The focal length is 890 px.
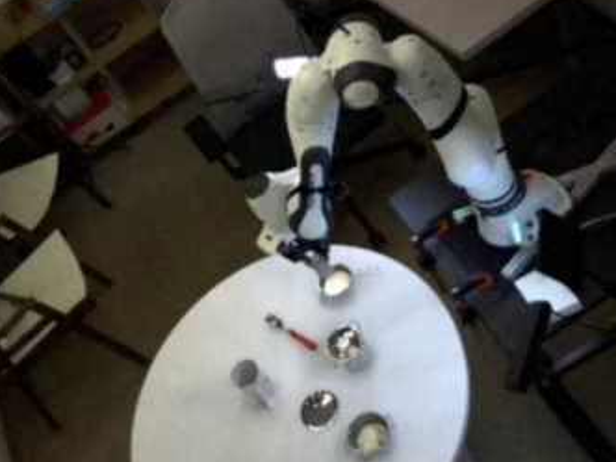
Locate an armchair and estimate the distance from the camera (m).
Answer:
[23,199], 3.761 m

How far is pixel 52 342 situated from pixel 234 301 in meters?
1.032

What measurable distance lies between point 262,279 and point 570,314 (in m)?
0.857

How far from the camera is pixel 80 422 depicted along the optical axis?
3444 mm

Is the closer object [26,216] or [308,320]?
[308,320]

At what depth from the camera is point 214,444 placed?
226.1 cm

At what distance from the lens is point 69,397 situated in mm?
3536

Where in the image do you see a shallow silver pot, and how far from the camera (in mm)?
(366, 433), 2110 mm

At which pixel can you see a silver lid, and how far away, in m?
(325, 407), 2.189 m

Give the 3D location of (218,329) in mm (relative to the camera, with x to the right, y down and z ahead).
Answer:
(-250, 272, 2464)

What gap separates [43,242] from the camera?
3457 mm

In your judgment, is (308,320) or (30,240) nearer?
(308,320)

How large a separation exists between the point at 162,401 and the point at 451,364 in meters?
0.794

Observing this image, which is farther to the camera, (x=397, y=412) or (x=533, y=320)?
(x=397, y=412)

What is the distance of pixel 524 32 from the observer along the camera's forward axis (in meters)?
3.658

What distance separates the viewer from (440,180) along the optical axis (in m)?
2.392

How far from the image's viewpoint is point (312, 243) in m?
2.193

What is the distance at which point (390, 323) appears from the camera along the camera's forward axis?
2252 mm

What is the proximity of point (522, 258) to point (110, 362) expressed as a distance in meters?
1.991

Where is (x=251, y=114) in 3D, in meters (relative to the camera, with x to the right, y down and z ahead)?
(-0.159, -0.328, 2.473)
